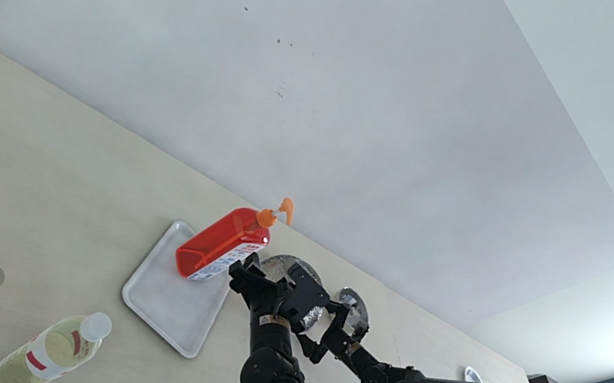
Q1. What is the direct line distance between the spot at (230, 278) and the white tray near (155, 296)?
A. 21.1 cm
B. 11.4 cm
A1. A. 21.1 cm

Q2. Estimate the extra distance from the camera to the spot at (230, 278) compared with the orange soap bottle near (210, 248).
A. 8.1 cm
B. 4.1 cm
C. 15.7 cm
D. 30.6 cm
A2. C. 15.7 cm

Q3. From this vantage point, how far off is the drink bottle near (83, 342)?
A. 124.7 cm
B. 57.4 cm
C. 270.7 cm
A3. B. 57.4 cm

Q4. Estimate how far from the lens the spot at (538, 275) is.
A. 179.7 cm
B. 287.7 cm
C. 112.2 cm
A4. A. 179.7 cm

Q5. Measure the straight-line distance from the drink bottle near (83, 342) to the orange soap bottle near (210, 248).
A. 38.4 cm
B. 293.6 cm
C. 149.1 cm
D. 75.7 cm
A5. A. 38.4 cm

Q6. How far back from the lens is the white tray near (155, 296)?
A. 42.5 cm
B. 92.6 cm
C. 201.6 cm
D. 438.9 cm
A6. B. 92.6 cm

